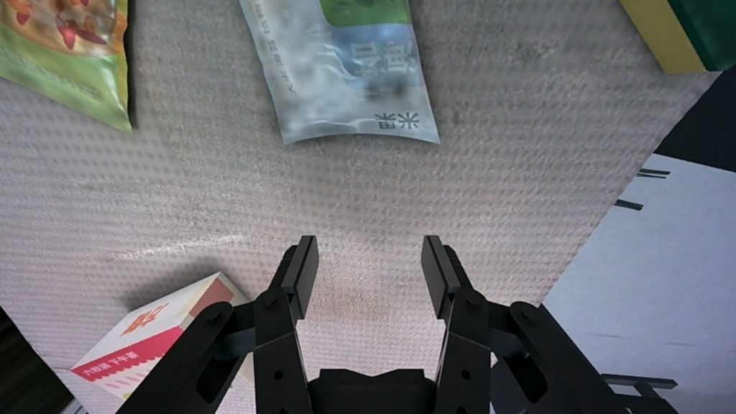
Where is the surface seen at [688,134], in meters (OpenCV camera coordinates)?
(0.355, -0.080, 0.256)

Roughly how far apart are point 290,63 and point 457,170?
0.469 ft

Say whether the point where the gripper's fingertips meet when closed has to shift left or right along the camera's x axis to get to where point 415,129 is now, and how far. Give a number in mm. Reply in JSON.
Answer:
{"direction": "right", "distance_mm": 33}

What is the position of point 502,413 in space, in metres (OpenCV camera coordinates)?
(0.251, 0.385, 0.431)

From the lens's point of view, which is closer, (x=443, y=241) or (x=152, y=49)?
(x=152, y=49)

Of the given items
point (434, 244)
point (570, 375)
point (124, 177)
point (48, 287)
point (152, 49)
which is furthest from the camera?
point (48, 287)

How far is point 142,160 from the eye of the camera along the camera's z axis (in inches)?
7.28

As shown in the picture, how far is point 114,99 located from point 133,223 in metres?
0.115

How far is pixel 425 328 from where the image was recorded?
0.939ft

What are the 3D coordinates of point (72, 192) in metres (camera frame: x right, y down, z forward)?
(-0.253, -0.012, 0.197)

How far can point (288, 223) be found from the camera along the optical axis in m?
0.214

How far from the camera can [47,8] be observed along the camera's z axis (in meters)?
0.127

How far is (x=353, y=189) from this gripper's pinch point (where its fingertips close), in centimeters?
8.0

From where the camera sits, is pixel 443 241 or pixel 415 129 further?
pixel 443 241

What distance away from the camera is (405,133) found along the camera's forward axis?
0.168 m

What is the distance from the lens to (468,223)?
0.215 metres

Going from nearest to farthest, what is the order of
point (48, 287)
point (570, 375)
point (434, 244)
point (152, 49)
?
1. point (570, 375)
2. point (434, 244)
3. point (152, 49)
4. point (48, 287)

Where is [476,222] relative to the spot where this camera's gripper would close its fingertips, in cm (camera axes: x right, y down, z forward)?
(10.0, -1.0, 8.5)

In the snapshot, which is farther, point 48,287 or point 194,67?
point 48,287

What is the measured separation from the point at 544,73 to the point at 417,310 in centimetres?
24.8

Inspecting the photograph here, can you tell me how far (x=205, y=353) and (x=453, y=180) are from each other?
0.187 m

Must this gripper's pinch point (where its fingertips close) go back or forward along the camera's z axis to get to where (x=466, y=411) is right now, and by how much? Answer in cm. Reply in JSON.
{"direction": "back", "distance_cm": 7.5}

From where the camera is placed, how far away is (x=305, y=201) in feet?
0.667

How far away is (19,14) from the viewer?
0.126m

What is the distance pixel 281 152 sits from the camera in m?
0.183

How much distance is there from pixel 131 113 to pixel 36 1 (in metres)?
0.062

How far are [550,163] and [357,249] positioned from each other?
7.16 inches
